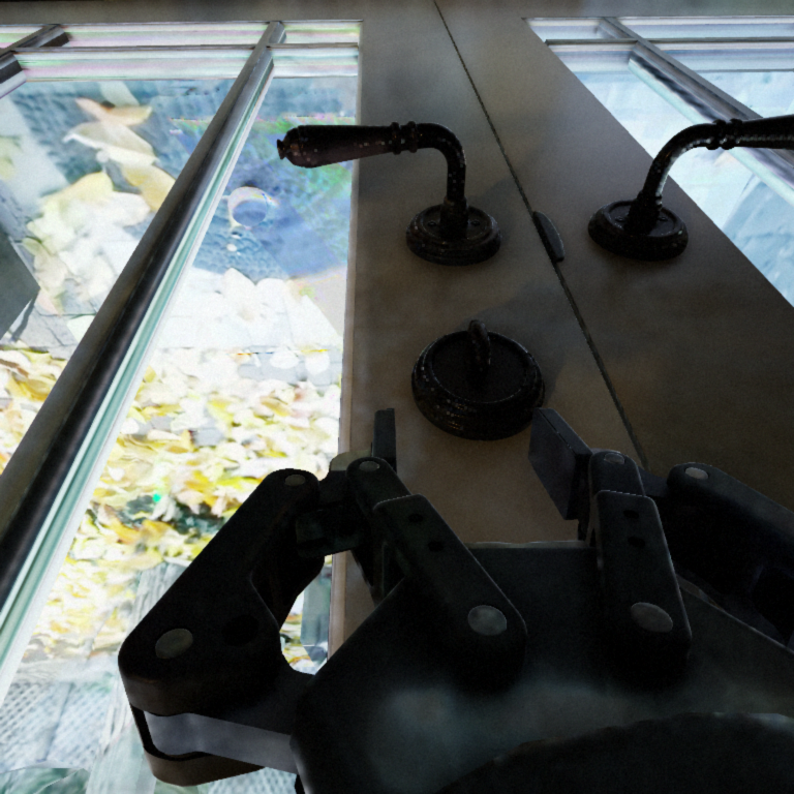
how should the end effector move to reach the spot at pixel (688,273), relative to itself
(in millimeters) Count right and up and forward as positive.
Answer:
[168, 35, 152]
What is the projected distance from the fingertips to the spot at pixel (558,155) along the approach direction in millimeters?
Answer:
316
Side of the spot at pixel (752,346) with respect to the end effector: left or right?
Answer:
right
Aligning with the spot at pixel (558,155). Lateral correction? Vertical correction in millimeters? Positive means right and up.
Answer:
[131, 116]
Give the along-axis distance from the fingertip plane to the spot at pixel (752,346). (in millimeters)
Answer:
90
